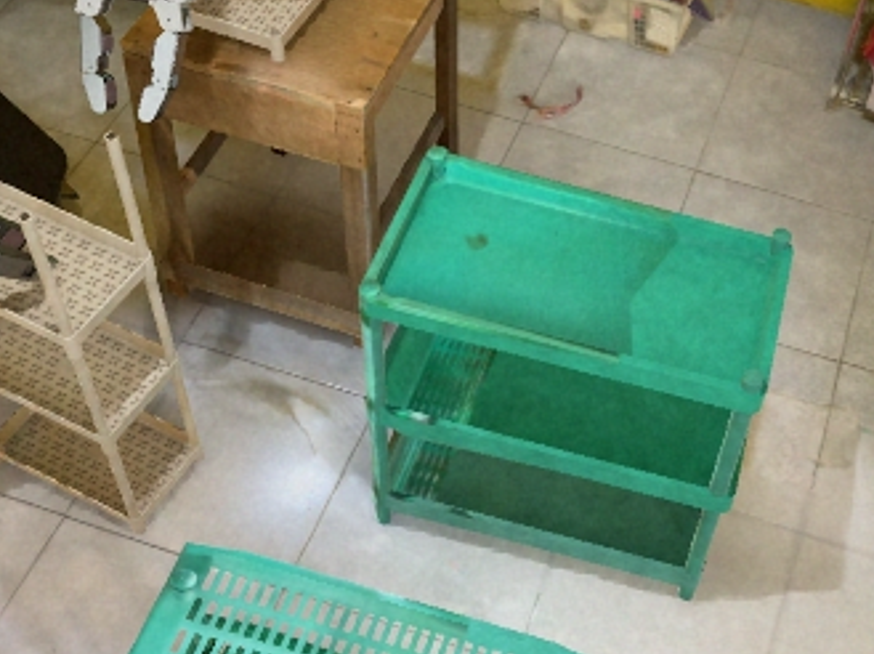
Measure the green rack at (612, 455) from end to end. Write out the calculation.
True span ≈ 57.7 cm
Opposite edges: (361, 325), (751, 418)
Span in the image = √((751 - 361)² + (418 - 325)²) = 401 px
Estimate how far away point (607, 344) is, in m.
1.92
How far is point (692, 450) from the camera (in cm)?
217.8
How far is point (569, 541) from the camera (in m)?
2.28
